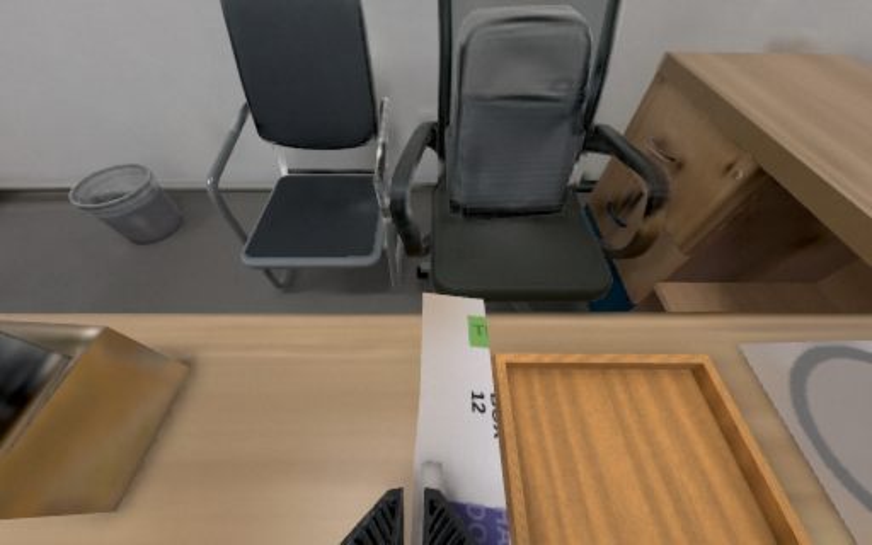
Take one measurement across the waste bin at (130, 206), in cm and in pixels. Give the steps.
Actual size: about 28.4 cm
Edge pixels: (112, 228), (151, 170)
Size in pixels = sqrt((151 - 112)^2 + (228 - 170)^2) = 70 px
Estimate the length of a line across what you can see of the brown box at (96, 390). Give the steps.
Actual size: about 12.8 cm
Edge pixels: (96, 325), (96, 512)
Size in pixels = 512 - 325 = 187 px
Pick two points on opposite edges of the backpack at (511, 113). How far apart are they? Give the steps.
Actual size: about 31.2 cm
Edge pixels: (453, 108), (582, 119)
Size in pixels = sqrt((582 - 453)^2 + (119 - 108)^2) = 129 px
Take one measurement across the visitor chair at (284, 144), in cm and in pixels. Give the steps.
Actual size: about 47.4 cm
Edge pixels: (223, 144), (387, 144)
Size in pixels = 387 - 223 = 164 px
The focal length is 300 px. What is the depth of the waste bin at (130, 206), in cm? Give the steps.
Distance = focal length * actual size / size in pixels = 300 * 28.4 / 70 = 121.7 cm
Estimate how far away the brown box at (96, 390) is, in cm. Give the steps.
Distance = focal length * actual size / size in pixels = 300 * 12.8 / 187 = 20.5 cm
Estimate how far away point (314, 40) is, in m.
0.84
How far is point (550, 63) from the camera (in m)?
0.65
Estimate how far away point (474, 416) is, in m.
0.13
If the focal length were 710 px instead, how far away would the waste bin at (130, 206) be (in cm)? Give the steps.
Distance = focal length * actual size / size in pixels = 710 * 28.4 / 70 = 288.1 cm
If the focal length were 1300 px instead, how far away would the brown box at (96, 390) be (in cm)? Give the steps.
Distance = focal length * actual size / size in pixels = 1300 * 12.8 / 187 = 89.0 cm
